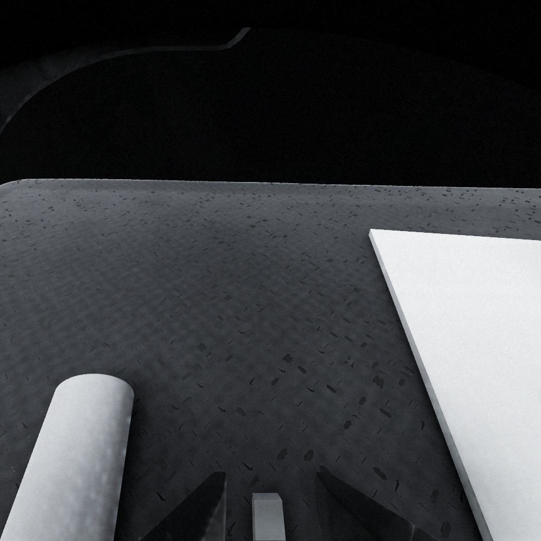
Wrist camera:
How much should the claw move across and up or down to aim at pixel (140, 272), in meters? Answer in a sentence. To center pixel (140, 272) on the tool axis, the gripper moves 0.088m left and 0.084m up.
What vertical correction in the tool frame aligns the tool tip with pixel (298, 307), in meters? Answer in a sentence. In the gripper's frame, pixel (298, 307)'s up/down displacement from the approach line is 0.057m up.
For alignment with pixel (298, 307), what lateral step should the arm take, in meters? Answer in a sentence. The side-to-side move that centers the gripper on pixel (298, 307) is 0.030m right.
